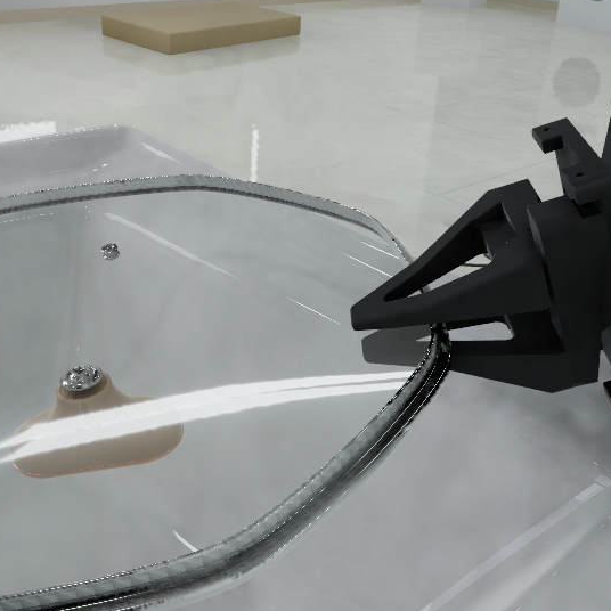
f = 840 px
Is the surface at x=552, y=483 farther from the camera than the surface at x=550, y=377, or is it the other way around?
I think the surface at x=552, y=483.
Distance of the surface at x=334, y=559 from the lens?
It's roughly 44.2 cm from the lens.
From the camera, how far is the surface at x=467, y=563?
39.3 cm from the camera.
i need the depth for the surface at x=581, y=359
It's 30.8 cm away.
